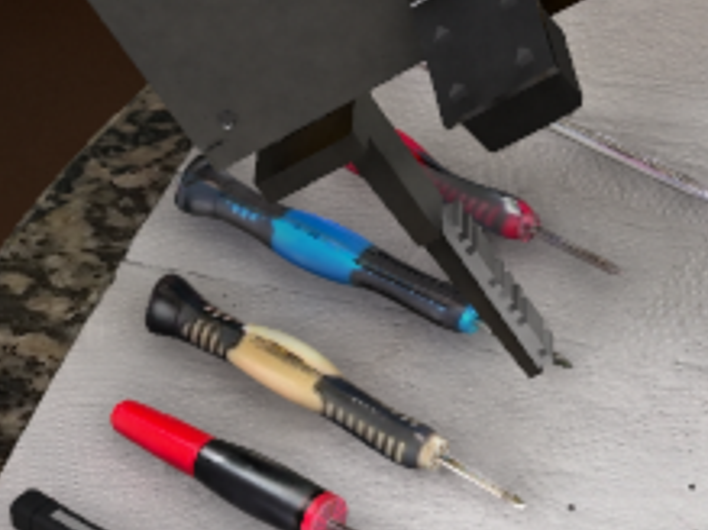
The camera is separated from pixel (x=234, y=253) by 104.8 cm.
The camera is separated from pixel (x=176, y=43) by 82.3 cm.
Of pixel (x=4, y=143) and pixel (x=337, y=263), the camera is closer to pixel (x=337, y=263).
